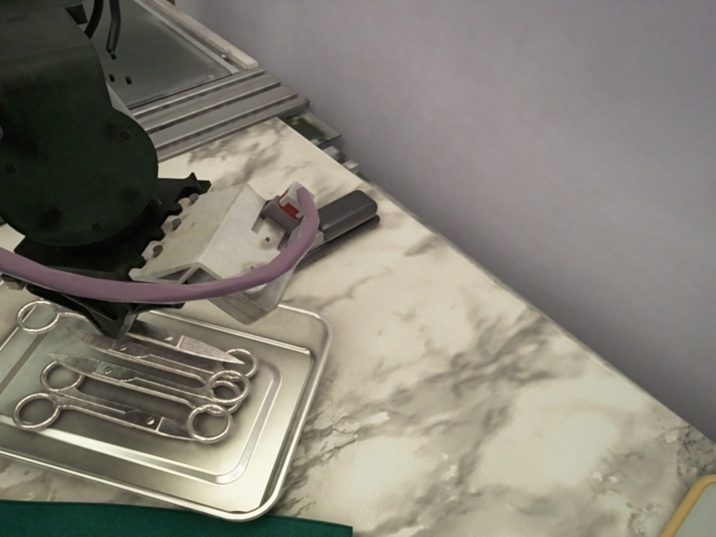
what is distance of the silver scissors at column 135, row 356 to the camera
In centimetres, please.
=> 42.3
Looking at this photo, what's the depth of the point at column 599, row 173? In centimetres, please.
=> 46.2
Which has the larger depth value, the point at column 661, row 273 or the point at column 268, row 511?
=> point at column 661, row 273
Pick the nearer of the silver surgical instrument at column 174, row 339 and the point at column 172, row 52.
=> silver surgical instrument at column 174, row 339
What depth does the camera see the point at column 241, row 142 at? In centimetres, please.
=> 61.7
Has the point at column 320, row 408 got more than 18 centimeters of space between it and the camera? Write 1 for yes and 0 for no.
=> 1
